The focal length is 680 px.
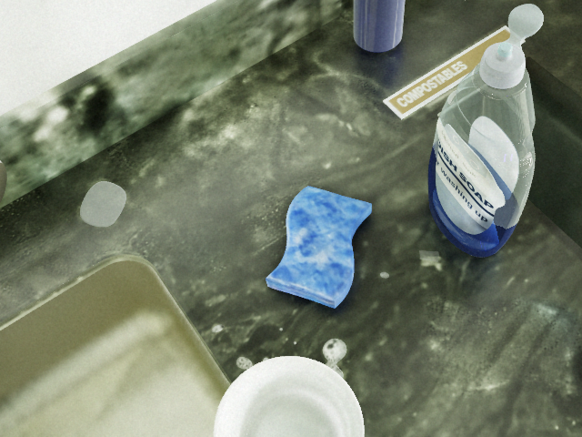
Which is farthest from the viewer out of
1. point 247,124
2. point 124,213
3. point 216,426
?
point 247,124

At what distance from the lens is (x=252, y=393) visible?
0.573 metres

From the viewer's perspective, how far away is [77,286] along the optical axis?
27.50 inches

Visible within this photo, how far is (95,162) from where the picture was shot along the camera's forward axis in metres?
0.747

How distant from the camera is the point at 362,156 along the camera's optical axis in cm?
72.3

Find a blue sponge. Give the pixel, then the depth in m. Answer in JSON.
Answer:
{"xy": [308, 218], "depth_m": 0.666}

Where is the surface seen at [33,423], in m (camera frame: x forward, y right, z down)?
(0.746, -0.283, 0.225)

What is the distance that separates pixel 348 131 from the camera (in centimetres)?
74.1

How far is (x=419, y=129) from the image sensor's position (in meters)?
0.735

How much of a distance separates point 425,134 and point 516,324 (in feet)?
0.743

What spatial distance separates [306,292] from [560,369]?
23.1 cm

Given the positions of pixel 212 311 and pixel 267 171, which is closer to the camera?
pixel 212 311

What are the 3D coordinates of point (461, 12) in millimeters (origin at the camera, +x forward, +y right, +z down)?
(820, 204, -247)

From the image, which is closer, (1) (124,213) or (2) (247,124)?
(1) (124,213)

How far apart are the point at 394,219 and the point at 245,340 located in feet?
0.620

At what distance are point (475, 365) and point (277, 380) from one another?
0.571 ft

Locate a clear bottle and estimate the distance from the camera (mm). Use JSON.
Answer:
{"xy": [473, 190], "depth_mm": 578}

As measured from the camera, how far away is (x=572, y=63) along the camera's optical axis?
76.6 cm

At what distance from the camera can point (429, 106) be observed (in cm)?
75.0
